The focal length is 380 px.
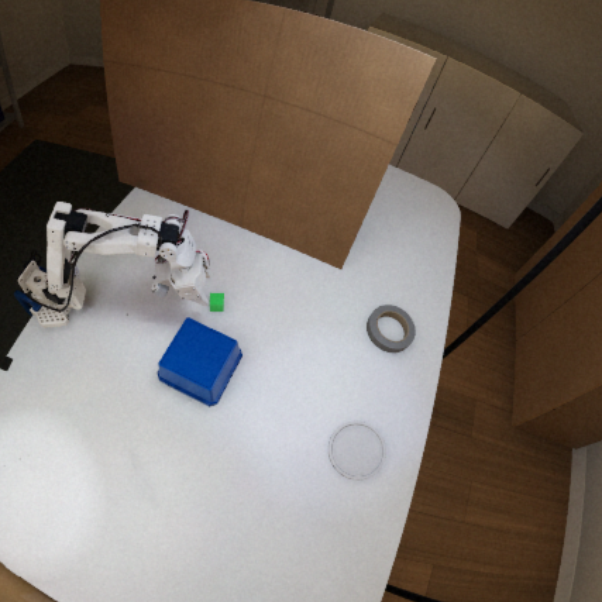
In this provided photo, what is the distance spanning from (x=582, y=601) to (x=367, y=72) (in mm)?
1900

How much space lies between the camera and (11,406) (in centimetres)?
51.0

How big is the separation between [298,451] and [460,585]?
1.139 m

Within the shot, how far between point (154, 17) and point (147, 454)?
27.38 inches

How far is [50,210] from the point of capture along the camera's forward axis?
5.355 feet

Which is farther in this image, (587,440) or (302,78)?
(587,440)

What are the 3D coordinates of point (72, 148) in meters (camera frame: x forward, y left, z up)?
(1.897, 1.363, 0.930)

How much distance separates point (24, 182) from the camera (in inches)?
67.23

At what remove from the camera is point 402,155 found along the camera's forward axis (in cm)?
201.6

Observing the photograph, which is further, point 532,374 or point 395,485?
point 532,374

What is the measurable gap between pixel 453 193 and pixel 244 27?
191.9 cm

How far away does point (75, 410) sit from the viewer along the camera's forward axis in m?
0.535

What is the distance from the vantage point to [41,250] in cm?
150.6

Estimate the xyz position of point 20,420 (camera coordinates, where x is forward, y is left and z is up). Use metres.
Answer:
(0.502, 0.475, -0.191)

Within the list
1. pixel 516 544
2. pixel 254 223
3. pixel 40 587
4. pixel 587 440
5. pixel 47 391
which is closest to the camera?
pixel 40 587

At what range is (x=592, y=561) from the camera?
3.220ft

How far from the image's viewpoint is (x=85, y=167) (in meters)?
1.827
